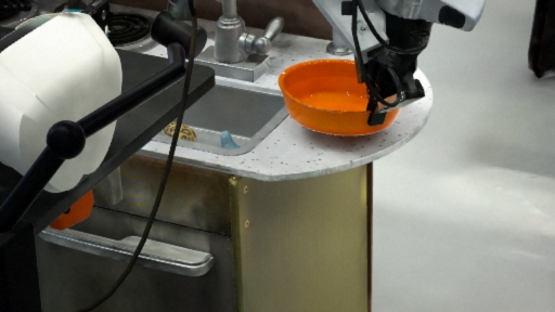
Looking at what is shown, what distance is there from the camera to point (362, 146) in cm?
222.3

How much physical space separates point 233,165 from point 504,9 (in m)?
1.938

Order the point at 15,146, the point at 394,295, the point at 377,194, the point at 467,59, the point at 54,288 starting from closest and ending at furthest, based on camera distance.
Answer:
the point at 15,146, the point at 54,288, the point at 394,295, the point at 377,194, the point at 467,59

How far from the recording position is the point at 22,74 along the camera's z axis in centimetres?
162.1

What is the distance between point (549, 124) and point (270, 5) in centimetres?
113.3

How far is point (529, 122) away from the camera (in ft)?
11.552

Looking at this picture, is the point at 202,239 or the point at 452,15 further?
the point at 202,239

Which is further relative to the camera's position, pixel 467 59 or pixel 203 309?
pixel 467 59

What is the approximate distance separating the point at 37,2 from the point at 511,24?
1.549 meters

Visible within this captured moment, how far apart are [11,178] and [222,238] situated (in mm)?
574

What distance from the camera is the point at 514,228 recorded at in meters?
3.164

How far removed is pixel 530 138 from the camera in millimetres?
3464

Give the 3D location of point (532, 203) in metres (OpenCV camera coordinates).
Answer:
(0.456, 0.084, 3.241)

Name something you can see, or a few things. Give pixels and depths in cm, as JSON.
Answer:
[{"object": "tap lever", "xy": [252, 44], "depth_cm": 238.8}]

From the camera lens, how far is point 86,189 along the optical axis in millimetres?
1761

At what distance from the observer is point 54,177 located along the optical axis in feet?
5.419

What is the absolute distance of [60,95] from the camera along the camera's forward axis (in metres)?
1.631

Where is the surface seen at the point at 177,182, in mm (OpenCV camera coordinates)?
(-123, 33, 2234)
